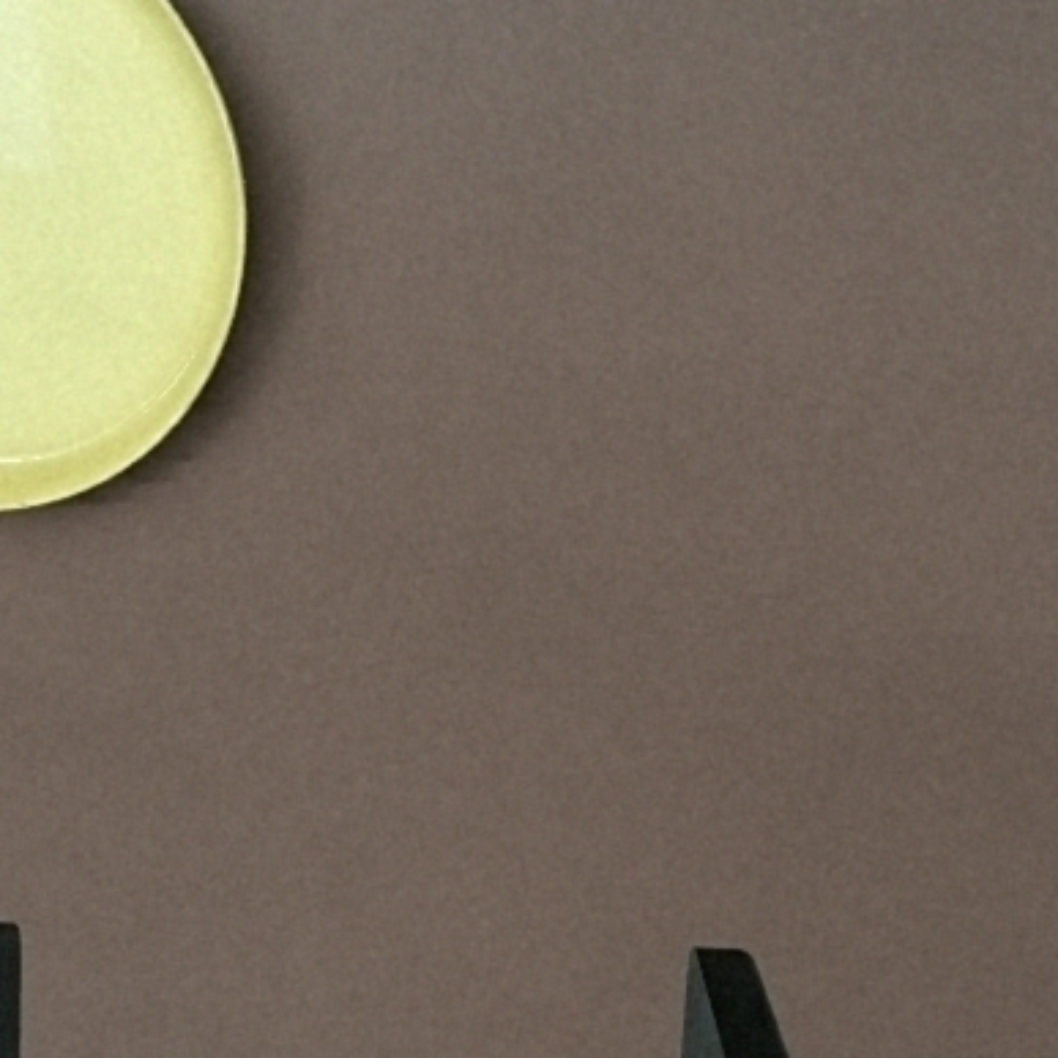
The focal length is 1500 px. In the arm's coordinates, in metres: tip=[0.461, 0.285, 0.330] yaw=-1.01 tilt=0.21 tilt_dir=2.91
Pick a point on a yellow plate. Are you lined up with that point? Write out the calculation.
Yellow plate: pixel (50, 198)
Spot straight below the gripper: (610, 383)
Gap right in the image: about -0.168 m
Gap up in the image: about 0.041 m
Image right, in the arm's axes = (cos(yaw), sin(yaw)) = (cos(-1.01), sin(-1.01)) = (0.532, -0.847)
Image up, in the arm's axes = (-sin(yaw), cos(yaw)) = (0.847, 0.532)
Move = gap right * image right + gap up * image up = -0.168 * (0.532, -0.847) + 0.041 * (0.847, 0.532) = (-0.055, 0.164) m
Goal = tip + move = (0.461, 0.285) + (-0.055, 0.164) = (0.406, 0.449) m
Length of the move = sqrt((-0.055)^2 + 0.164^2) = 0.173 m
Lined up (within 0.02 m)? 0.173 >= 0.02, so no
